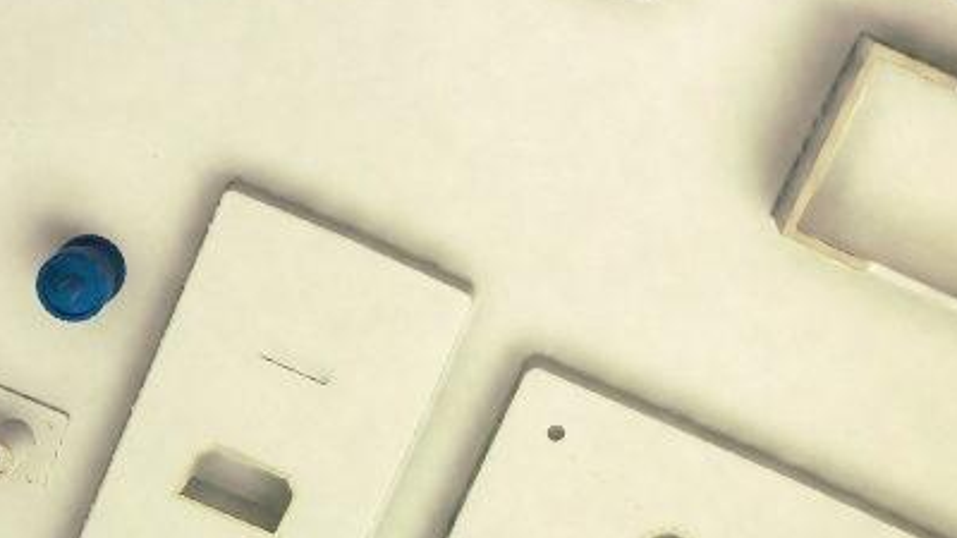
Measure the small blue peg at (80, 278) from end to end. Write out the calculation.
Real size ≈ 1.9 cm
Opposite edges: (48, 311), (114, 245)
Apparent size = √((114 − 48)² + (311 − 245)²) = 93 px
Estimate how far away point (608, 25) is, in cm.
39.6
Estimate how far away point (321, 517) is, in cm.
40.9
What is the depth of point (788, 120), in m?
0.399
